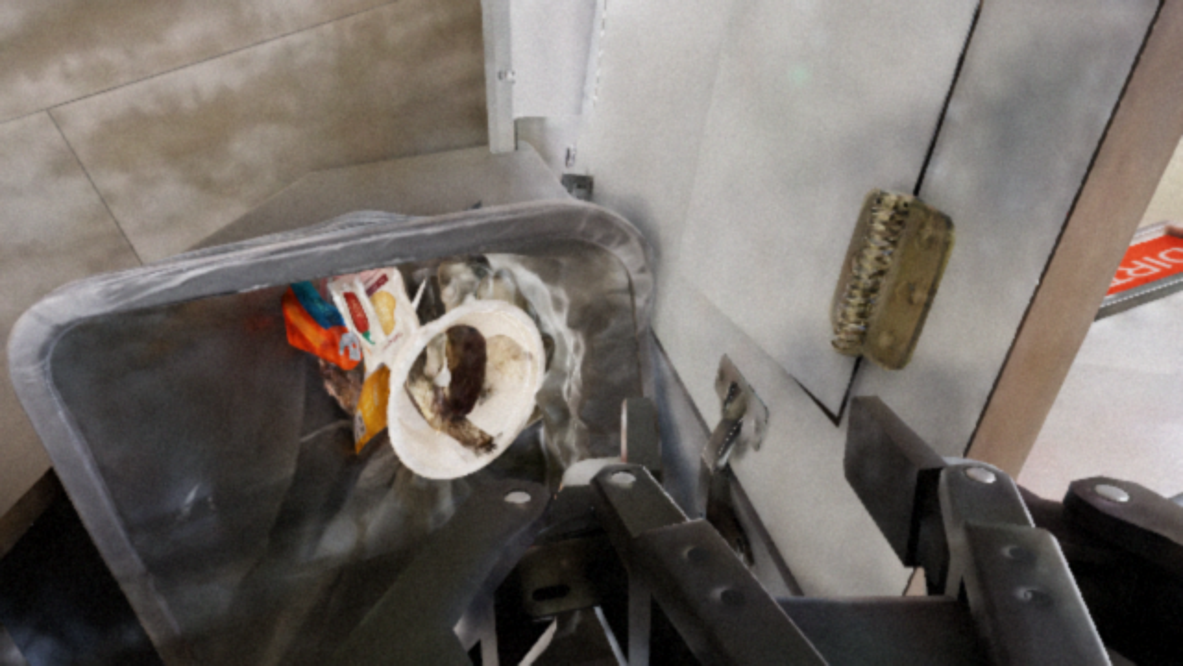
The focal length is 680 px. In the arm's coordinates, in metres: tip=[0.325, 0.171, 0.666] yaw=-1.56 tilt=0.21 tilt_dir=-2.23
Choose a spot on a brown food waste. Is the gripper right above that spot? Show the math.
Brown food waste: pixel (440, 369)
Going straight down, the gripper lands at: (536, 106)
Error right in the picture ≈ -0.111 m
Error up in the picture ≈ -0.159 m
Picture right, in the arm's axes = (cos(yaw), sin(yaw)) = (cos(-1.56), sin(-1.56)) = (0.011, -1.000)
Picture up, in the arm's axes = (-sin(yaw), cos(yaw)) = (1.000, 0.011)
Move = error right · picture right + error up · picture up = -0.111 · (0.011, -1.000) + (-0.159) · (1.000, 0.011) = (-0.160, 0.109) m
New position = tip + move = (0.325, 0.171) + (-0.160, 0.109) = (0.165, 0.280) m
Distance to move = √((-0.160)² + 0.109²) = 0.194 m
Lined up (within 0.02 m)? 0.194 ≥ 0.02, so no
